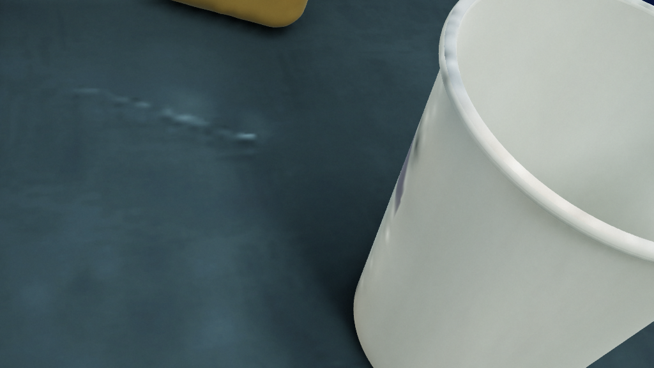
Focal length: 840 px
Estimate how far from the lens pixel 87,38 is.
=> Roughly 24.7 cm.
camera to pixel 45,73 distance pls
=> Roughly 23.4 cm.
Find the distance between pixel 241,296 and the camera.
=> Roughly 20.5 cm.
